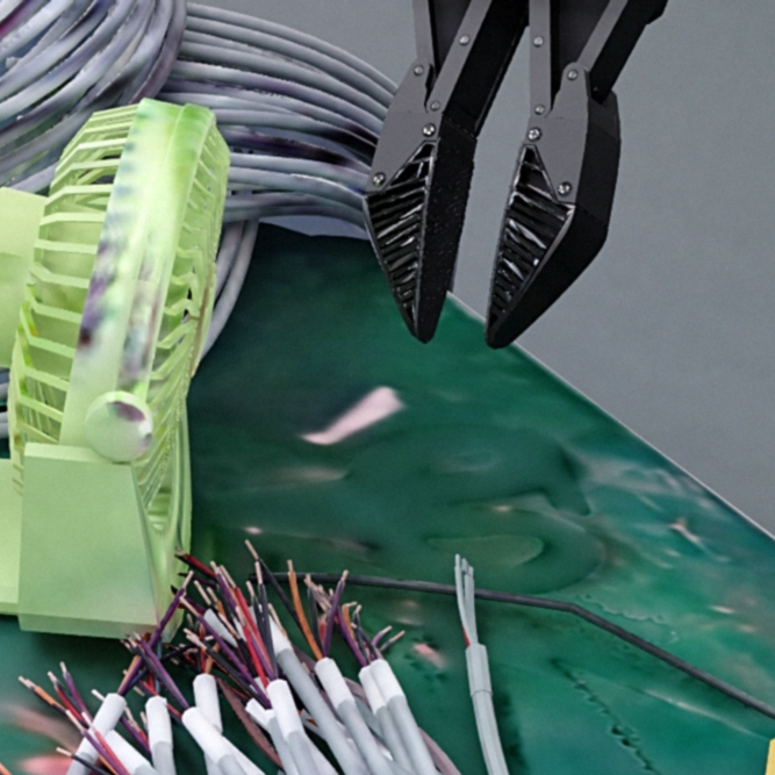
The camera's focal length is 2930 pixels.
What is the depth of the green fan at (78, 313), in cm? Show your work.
Real size ≈ 17.7 cm
Endpoints: (46, 631), (100, 111)
Size in pixels = √((100 - 46)² + (631 - 111)²) = 523 px
Distance from the camera = focal length · real size / size in pixels = 2930 · 17.7 / 523 = 99.2 cm
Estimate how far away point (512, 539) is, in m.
1.12
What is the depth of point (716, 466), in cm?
264.7
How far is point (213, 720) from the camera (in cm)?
96.9
